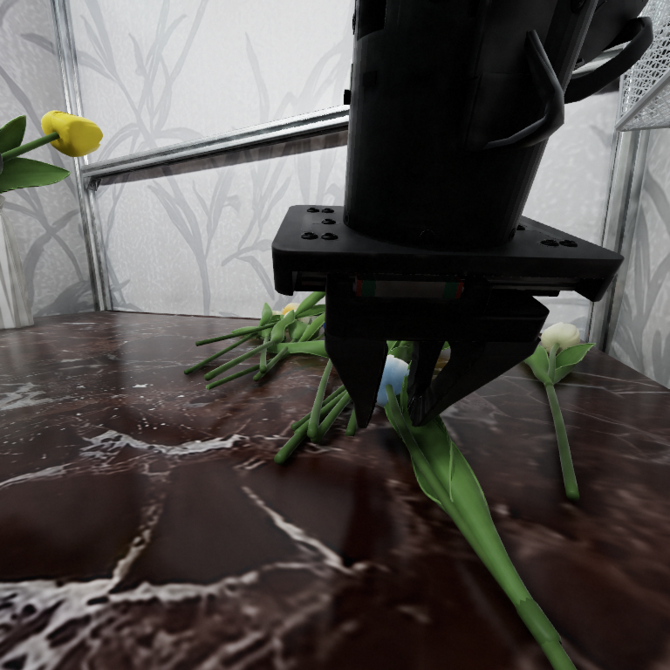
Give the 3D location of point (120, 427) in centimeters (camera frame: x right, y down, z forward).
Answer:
(-13.1, 5.7, 18.6)

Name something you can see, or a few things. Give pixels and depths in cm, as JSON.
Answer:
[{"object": "ivory tulip", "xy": [554, 366], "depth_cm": 26.4}, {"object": "mesh basket", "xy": [642, 125], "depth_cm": 21.9}, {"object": "yellow tulip", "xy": [30, 173], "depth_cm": 25.7}]

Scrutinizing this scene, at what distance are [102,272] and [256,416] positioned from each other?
0.98m

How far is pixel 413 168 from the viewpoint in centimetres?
7.7

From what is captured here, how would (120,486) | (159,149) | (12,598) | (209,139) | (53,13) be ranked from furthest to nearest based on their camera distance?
(53,13), (159,149), (209,139), (120,486), (12,598)

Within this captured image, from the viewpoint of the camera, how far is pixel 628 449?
15.8 cm

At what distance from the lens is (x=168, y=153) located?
0.72m

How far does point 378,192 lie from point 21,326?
77.3cm

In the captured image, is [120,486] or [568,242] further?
[120,486]

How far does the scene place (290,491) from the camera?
0.13 metres

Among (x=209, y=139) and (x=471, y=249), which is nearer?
(x=471, y=249)

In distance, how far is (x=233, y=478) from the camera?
0.14m

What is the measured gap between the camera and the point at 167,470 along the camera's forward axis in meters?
0.14

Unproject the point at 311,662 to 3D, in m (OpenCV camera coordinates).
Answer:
(-0.006, 0.077, 0.072)

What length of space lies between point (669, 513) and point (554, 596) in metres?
0.07

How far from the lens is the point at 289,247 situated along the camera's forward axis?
8.2 cm

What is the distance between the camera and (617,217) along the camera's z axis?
0.42m

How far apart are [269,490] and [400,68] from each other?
0.15 m
